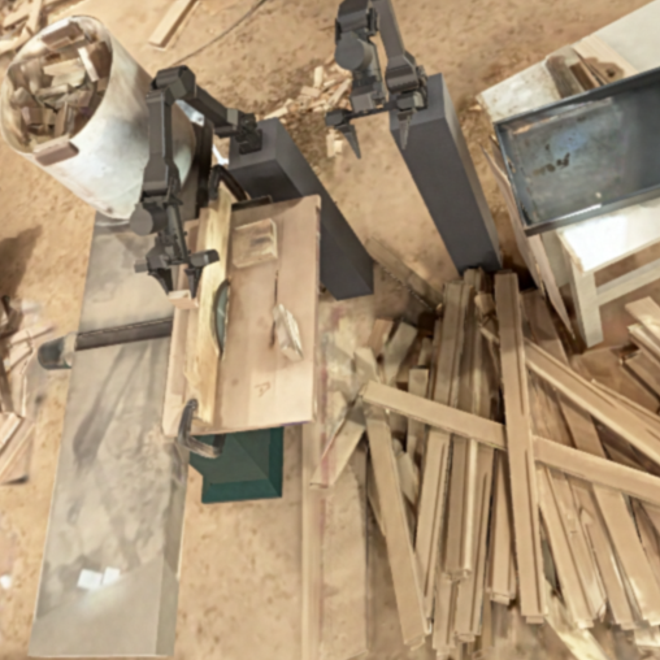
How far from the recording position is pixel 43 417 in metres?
3.043

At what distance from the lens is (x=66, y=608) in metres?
1.706

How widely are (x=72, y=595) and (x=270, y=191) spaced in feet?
3.734

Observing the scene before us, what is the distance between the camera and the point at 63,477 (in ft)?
6.066

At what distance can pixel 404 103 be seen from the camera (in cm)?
142.9

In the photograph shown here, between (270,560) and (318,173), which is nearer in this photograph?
(270,560)

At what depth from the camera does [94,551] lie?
1737mm

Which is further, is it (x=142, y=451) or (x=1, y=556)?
(x=1, y=556)

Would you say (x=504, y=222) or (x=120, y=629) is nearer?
(x=120, y=629)

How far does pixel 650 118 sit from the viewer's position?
1.666 meters

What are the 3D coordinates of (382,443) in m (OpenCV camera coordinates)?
(0.157, 0.340, 2.296)

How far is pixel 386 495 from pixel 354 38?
130.9 centimetres

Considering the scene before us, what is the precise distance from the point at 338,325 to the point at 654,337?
1031 mm

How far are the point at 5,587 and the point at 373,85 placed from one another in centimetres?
234.8

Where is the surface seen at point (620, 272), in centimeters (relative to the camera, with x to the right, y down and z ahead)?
(90.9, -18.1, 240.3)

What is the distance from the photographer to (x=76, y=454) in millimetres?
1862

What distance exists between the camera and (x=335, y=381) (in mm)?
2566
